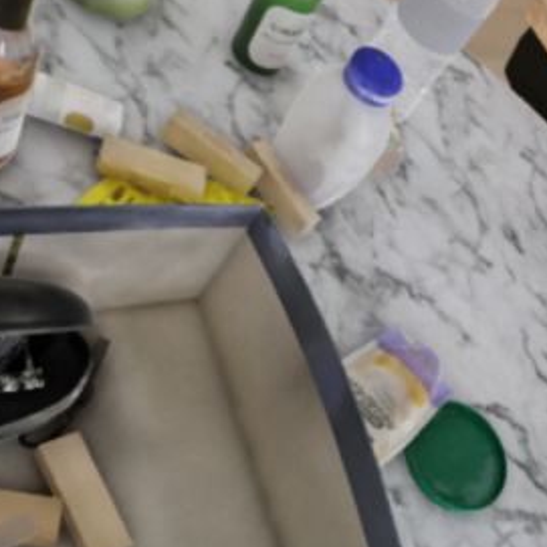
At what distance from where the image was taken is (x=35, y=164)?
0.648 m

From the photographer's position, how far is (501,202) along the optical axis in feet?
2.725

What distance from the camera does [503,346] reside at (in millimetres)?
743

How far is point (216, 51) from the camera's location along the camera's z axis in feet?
2.545

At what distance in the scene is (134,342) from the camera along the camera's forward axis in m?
0.604

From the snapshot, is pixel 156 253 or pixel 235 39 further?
pixel 235 39

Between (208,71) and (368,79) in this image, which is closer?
(368,79)

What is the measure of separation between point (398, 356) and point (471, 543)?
14.5 centimetres

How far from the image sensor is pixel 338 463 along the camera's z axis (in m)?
0.519

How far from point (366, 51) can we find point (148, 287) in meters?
0.218

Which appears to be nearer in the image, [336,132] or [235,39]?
[336,132]

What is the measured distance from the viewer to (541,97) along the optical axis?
99.0 centimetres

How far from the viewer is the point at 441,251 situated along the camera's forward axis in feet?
2.518

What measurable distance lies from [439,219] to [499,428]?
0.193 metres

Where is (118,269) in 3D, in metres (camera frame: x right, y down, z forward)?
(-0.094, -0.001, 0.568)

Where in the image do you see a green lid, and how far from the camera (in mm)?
[453, 441], 668 mm

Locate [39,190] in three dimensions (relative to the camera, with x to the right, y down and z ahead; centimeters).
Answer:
(-15.7, -5.4, 63.9)

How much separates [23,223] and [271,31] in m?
0.323
